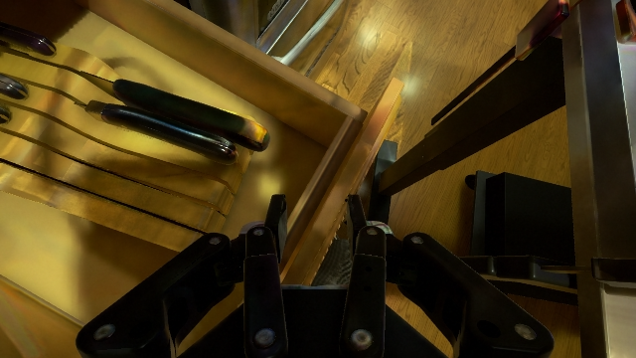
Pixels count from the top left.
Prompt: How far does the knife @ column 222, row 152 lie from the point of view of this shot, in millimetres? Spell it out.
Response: Two hundred thirty-three millimetres

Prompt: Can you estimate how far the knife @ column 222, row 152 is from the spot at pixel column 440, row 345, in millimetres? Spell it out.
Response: One thousand one hundred thirty millimetres

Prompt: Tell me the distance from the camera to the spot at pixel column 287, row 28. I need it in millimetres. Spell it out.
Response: Five hundred ninety-nine millimetres

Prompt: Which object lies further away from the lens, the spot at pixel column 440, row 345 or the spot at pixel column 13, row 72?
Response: The spot at pixel column 440, row 345

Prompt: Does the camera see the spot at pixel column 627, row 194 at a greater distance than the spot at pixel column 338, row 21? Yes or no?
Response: No

